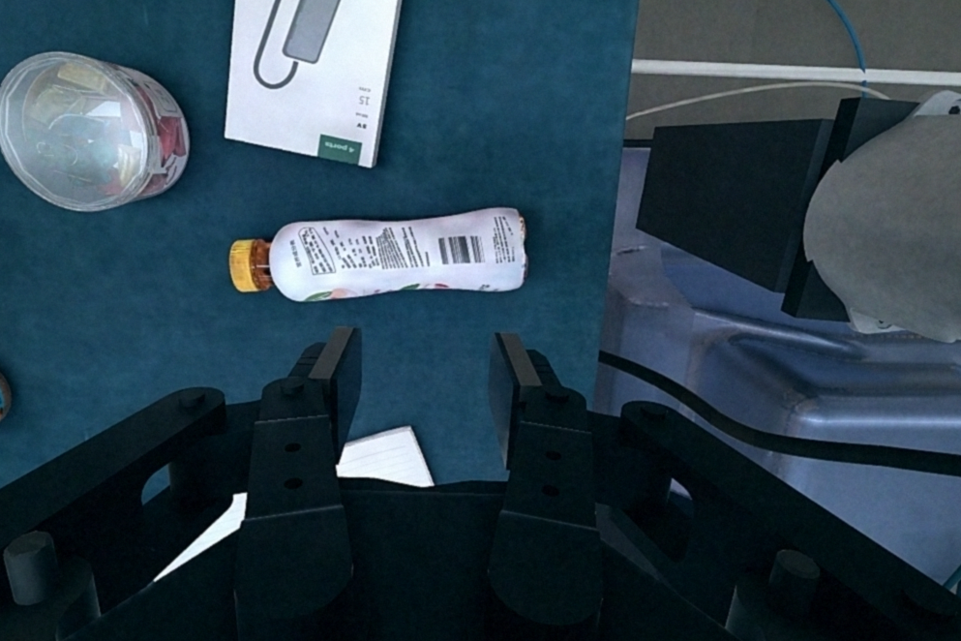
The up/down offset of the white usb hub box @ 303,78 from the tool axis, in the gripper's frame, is 10.2 cm up.
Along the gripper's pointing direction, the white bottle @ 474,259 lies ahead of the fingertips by 23.1 cm.
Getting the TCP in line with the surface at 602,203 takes 13.8 cm right and 1.1 cm up.
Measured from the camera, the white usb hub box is 38.0 cm away.
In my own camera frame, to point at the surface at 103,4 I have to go up.
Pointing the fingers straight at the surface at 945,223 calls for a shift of 30.9 cm right and 1.3 cm up.
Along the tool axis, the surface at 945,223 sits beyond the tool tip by 17.5 cm.
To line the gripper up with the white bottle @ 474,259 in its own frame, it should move 3.2 cm right and 2.1 cm down.
